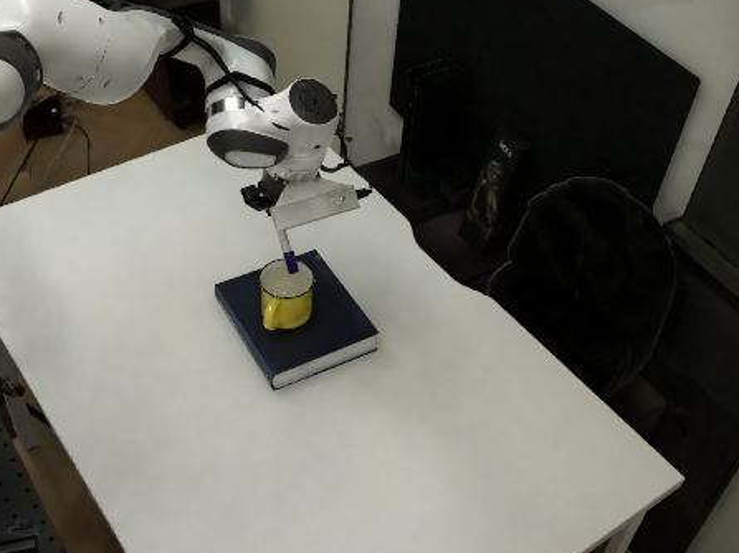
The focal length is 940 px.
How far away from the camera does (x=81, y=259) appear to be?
1.773 meters

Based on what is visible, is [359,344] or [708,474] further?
[708,474]

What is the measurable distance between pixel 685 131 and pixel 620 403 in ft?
1.860

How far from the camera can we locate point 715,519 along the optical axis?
1.927 m

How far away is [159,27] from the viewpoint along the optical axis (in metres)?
1.159

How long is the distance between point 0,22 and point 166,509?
75.8 cm

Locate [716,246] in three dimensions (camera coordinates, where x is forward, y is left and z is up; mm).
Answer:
(1657, -607, 52)

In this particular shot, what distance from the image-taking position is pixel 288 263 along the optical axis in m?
1.565

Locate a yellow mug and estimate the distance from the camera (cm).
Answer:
(293,299), 157.2 cm

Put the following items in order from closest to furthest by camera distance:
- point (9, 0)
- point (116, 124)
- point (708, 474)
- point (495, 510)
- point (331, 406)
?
1. point (9, 0)
2. point (495, 510)
3. point (331, 406)
4. point (708, 474)
5. point (116, 124)

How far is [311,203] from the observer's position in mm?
1384

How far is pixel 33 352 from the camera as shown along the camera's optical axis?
1.609m

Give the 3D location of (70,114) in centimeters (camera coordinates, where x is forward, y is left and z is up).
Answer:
(324.7, 104.4, 56.5)

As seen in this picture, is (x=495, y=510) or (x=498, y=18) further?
(x=498, y=18)

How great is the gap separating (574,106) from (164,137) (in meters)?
1.764

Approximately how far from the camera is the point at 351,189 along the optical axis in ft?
4.615

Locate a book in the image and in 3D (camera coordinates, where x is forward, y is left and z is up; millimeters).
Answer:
(283,354), at (1588, 146, -132)

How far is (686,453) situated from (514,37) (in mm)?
918

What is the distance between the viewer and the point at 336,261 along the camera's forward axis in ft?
5.957
